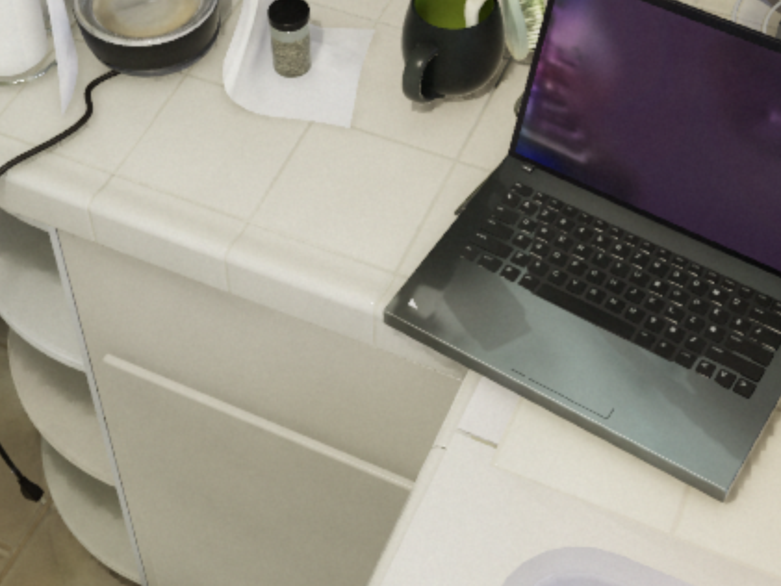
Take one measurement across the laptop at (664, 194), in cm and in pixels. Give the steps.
Physical size ≈ 37.0 cm
Edges: (554, 415), (748, 28)
Size in the image = sqrt((748 - 554)^2 + (415 - 28)^2) = 433 px
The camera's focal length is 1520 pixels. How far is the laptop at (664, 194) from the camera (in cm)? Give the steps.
Distance from the camera = focal length * physical size / size in the image = 1520 * 37.0 / 433 = 129.9 cm
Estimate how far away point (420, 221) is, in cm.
145.7
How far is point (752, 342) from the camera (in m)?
1.311
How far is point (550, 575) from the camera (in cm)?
120.1
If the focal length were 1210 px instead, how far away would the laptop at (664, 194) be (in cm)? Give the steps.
Distance from the camera = focal length * physical size / size in the image = 1210 * 37.0 / 433 = 103.4 cm
